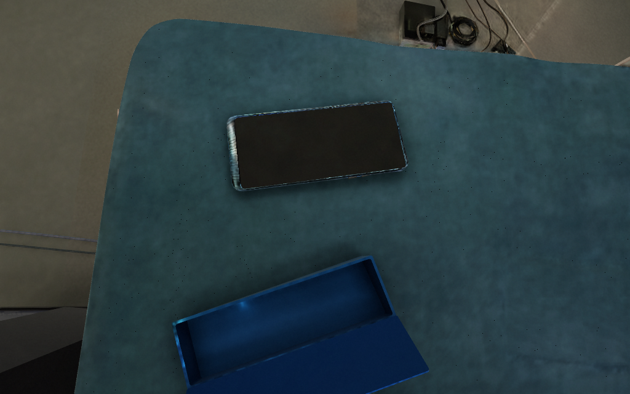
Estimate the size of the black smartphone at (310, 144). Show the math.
Physical span ~ 16.6 cm
Endpoints: (229, 154), (401, 134)
Span in pixels = sqrt((401 - 229)**2 + (154 - 134)**2) = 173 px
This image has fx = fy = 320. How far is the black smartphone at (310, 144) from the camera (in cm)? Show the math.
Distance = focal length * physical span / span in pixels = 320 * 16.6 / 173 = 30.7 cm
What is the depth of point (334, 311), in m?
0.278
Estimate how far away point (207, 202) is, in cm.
28.7
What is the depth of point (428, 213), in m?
0.310
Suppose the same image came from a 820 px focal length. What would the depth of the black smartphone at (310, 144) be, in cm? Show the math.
Distance = focal length * physical span / span in pixels = 820 * 16.6 / 173 = 78.7 cm
